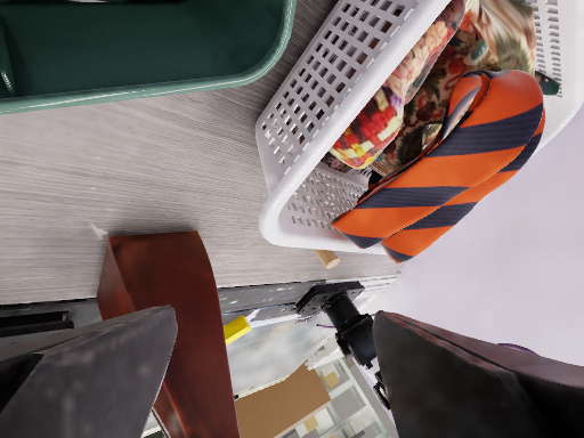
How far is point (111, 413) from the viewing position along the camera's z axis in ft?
0.238

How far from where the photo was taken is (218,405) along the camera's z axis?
0.266 m

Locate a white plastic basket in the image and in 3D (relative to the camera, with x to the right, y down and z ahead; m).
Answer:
[282, 226], at (-0.007, 0.006, 0.256)

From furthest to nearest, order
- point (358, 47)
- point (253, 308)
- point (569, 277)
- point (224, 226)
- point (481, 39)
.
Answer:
point (569, 277), point (253, 308), point (224, 226), point (481, 39), point (358, 47)

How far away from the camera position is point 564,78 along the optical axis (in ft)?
1.074

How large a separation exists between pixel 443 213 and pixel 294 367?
1036mm

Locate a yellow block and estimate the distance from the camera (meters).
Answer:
(234, 333), 0.563 meters

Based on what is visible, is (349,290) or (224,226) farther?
(349,290)

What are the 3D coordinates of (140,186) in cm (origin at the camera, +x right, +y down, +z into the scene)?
(-13.0, -2.8, 28.7)

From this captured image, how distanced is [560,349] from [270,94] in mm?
833

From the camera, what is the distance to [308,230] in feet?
0.929

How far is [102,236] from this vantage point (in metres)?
0.305

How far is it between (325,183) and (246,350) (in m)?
0.519

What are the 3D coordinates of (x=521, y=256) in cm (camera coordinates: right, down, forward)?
(53.5, 8.6, 77.9)

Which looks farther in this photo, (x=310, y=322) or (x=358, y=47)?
(x=310, y=322)

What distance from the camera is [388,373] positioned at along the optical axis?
0.095m

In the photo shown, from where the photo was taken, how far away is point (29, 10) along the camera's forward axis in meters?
0.165

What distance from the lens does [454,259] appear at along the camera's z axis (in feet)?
2.872

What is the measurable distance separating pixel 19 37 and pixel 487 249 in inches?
36.27
